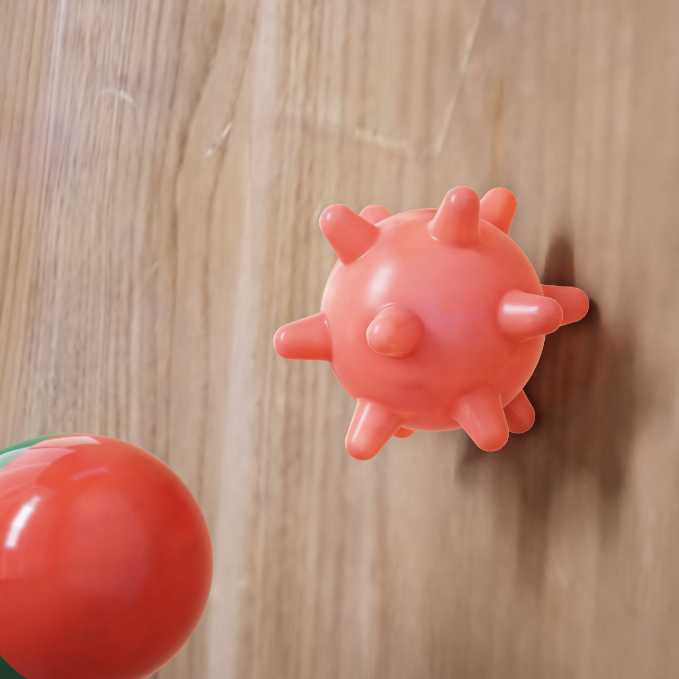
sensor-to-red spiky ball at pixel (410, 295) distance:
42 cm
the spot at (230, 314) camera distance:
55 cm
direct distance the red spiky ball at pixel (410, 295)–the spot at (514, 626):
9 cm
the spot at (284, 260) behind the spot at (678, 352) (depth):
11 cm
